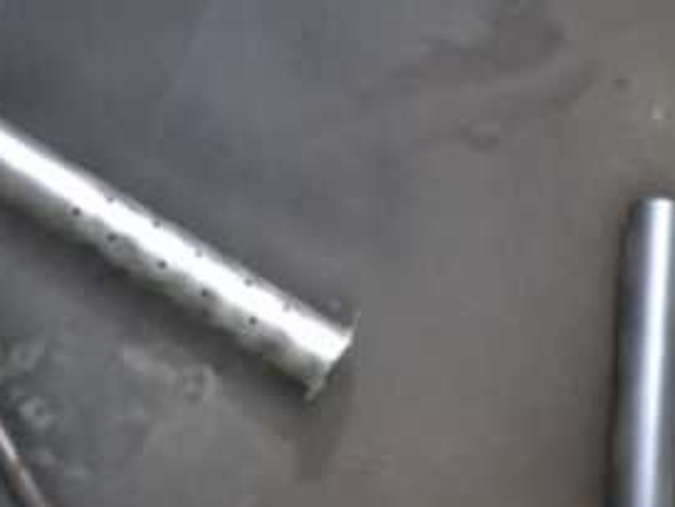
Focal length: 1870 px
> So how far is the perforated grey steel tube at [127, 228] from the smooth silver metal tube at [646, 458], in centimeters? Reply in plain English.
Roughly 19.5 centimeters.
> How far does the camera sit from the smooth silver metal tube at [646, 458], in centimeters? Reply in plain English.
That's 64.6 centimeters.
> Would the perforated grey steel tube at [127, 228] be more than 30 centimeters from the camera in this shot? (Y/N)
Y.
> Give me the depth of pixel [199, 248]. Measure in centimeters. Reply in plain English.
It's 62.7 centimeters away.
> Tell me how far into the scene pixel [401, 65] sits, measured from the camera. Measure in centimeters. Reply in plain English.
68.1 centimeters from the camera.
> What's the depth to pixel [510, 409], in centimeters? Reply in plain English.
66.3 centimeters from the camera.
